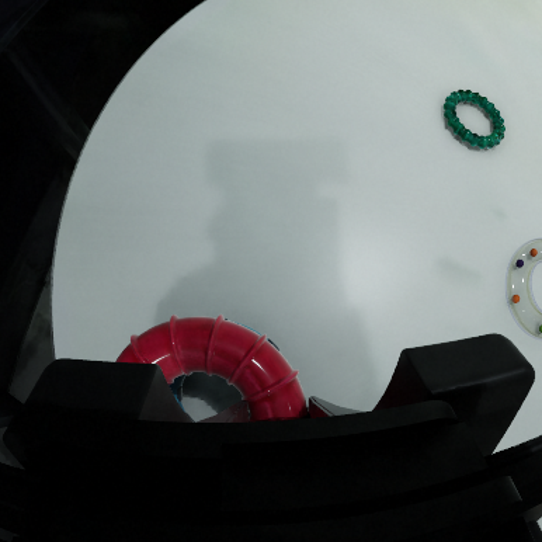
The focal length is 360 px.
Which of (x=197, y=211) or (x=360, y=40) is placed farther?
(x=360, y=40)

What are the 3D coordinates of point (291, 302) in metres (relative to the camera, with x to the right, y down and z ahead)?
(0.013, 0.021, 0.237)

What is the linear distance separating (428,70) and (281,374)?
0.310 m

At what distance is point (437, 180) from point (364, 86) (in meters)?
0.107

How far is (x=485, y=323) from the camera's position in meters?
0.230

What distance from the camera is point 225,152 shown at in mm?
263

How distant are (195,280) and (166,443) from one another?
0.685 ft

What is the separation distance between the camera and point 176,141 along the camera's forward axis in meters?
0.266

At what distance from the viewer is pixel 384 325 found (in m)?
0.232

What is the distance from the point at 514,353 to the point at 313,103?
274 millimetres

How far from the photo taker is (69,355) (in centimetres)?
22.9

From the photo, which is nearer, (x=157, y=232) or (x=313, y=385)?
(x=313, y=385)

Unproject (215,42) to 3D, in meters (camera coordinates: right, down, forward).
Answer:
(-0.057, -0.217, 0.292)

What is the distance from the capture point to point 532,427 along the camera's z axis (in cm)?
20.9

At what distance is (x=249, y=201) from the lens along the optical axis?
253 mm

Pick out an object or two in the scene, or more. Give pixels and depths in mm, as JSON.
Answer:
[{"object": "dark green ring", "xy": [476, 139], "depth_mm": 252}]

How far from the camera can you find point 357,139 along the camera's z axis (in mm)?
265

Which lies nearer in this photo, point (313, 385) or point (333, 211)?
point (313, 385)
